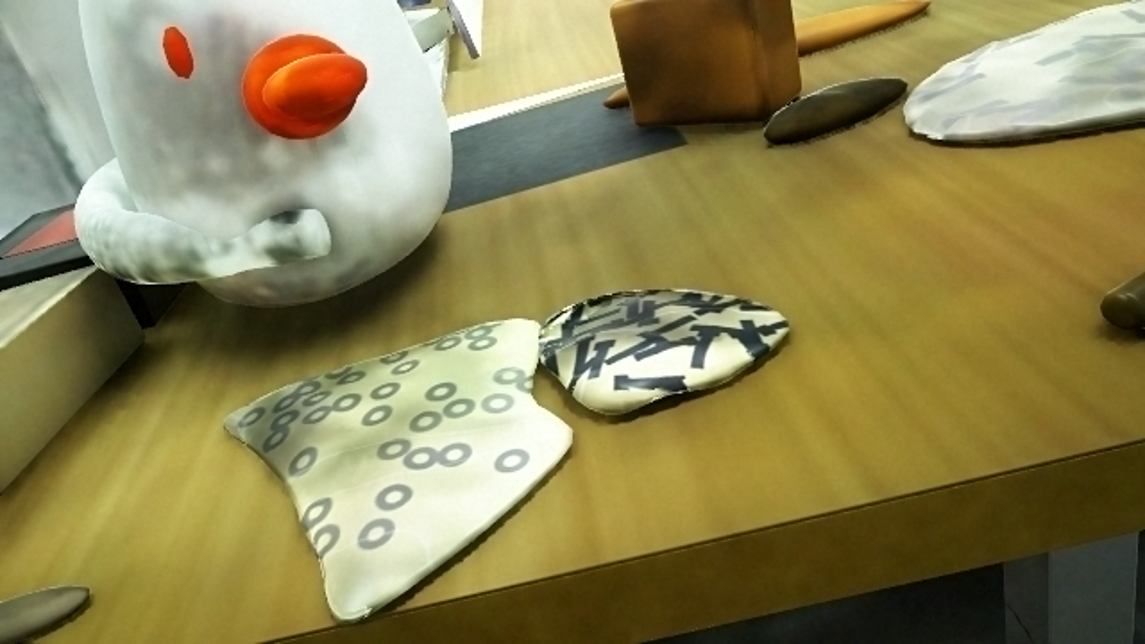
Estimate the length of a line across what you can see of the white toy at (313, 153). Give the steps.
Physical size ≈ 13.9 cm
Edges: (116, 153), (452, 153)
Size in the image = 452 - 116 = 336 px
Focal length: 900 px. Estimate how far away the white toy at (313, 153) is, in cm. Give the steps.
Depth = focal length · physical size / size in the image = 900 · 13.9 / 336 = 37.2 cm
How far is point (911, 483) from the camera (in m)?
0.223
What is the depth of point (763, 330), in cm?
29.3
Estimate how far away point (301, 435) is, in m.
0.305
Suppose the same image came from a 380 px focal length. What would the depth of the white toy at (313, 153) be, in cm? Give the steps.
Depth = focal length · physical size / size in the image = 380 · 13.9 / 336 = 15.7 cm
